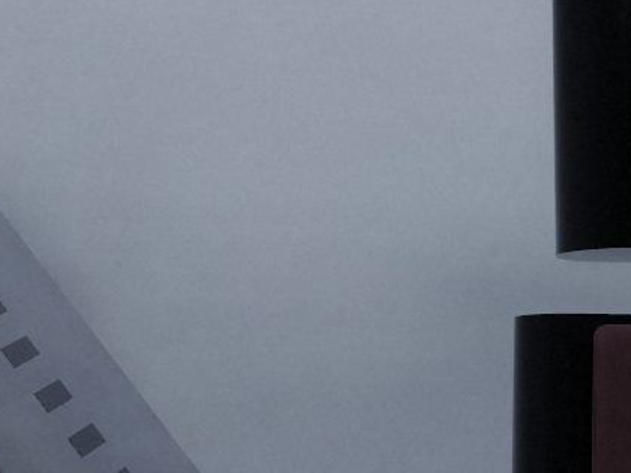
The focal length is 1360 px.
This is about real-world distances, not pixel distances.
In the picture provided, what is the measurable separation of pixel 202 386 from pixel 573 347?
0.109 meters

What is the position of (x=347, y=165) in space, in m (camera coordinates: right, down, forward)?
(0.005, -0.011, 0.219)

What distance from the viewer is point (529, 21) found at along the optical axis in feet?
0.711

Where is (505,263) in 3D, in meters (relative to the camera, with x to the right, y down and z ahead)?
(0.032, 0.005, 0.233)

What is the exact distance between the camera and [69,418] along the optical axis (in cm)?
12.5

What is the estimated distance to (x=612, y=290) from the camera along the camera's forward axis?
0.240m

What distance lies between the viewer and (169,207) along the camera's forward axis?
0.703ft

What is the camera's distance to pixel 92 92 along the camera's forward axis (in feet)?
0.670

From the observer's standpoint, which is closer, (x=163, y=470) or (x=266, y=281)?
(x=163, y=470)

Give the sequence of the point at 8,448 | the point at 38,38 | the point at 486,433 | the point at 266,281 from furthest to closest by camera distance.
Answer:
the point at 486,433 > the point at 266,281 > the point at 38,38 > the point at 8,448

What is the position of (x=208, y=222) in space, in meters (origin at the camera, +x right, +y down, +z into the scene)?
(-0.017, -0.002, 0.217)

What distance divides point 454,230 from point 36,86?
73mm

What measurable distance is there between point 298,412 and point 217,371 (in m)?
0.017

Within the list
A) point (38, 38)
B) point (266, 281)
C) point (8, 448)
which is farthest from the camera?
point (266, 281)

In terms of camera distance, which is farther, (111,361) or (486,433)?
(486,433)

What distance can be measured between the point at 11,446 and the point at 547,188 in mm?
130

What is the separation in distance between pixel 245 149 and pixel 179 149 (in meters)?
0.010

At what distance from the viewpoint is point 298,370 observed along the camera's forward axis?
0.231 m

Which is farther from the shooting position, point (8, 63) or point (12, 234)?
point (8, 63)

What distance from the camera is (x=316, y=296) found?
227 millimetres

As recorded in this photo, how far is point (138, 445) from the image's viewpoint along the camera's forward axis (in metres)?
0.127

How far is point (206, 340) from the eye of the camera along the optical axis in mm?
225
